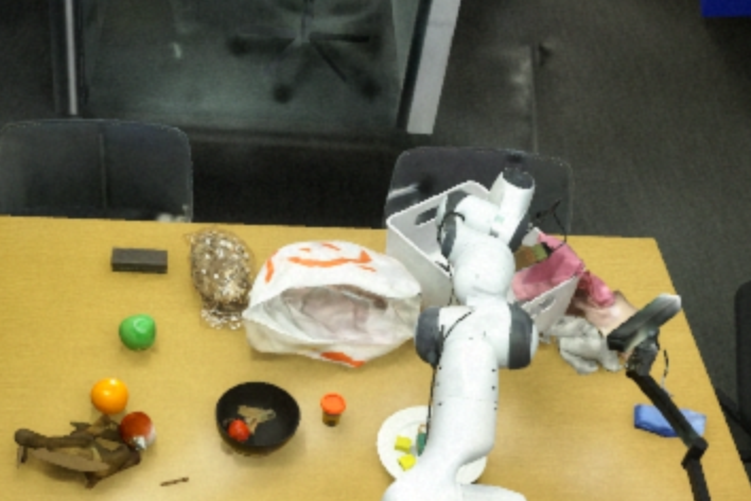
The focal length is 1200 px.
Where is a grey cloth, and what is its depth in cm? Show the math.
Pixel: (582, 347)
Endpoints: (555, 322), (610, 371)
Size in the image = √((610 - 555)² + (371 - 322)²) = 74 px
True size ≈ 16.7 cm
Depth = focal length × true size / size in the image = 1200 × 16.7 / 74 = 270.8 cm
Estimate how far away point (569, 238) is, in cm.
299.0
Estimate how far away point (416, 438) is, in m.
2.457
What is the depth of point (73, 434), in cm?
231.4
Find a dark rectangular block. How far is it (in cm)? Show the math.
Pixel: (158, 257)
Endpoints: (110, 259), (167, 262)
Size in the image = √((167 - 110)² + (262 - 259)²) = 57 px
True size ≈ 12.7 cm
Depth = focal length × true size / size in the image = 1200 × 12.7 / 57 = 267.4 cm
